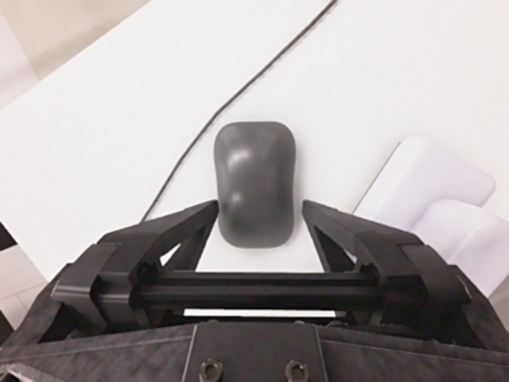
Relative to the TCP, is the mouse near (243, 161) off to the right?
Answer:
Nope
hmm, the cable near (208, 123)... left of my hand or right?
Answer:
That's left.
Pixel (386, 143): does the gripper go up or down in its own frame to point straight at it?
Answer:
For pointing at pixel (386, 143), the required vertical shift in the gripper frame is up.
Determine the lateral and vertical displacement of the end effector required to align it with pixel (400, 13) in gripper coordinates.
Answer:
Aligning the claw with pixel (400, 13) in the tool frame takes 10.2 cm to the right and 11.7 cm up.
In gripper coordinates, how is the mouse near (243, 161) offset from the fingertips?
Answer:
It's 1.1 cm to the left, 2.9 cm up and 0.9 cm forward.
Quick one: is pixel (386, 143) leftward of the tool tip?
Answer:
Nope
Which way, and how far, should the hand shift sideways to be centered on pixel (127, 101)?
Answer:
Close to 10.7 cm to the left.
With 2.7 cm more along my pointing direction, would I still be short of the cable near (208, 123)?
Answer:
Yep
